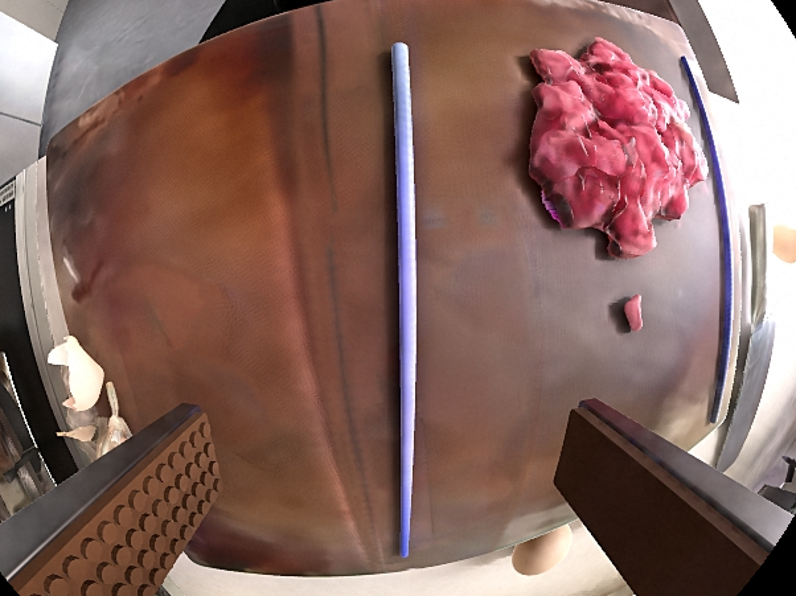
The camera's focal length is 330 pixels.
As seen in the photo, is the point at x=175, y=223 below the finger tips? No
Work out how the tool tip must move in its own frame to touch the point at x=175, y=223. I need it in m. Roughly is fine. 0.09 metres to the left / 0.06 metres up / 0.06 metres forward
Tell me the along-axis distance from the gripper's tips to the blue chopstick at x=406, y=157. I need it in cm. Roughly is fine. 6 centimetres
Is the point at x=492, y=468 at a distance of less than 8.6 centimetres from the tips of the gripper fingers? No
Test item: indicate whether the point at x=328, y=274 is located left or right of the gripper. Left
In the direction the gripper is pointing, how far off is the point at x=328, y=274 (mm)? 64 millimetres
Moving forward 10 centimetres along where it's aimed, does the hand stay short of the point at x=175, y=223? No
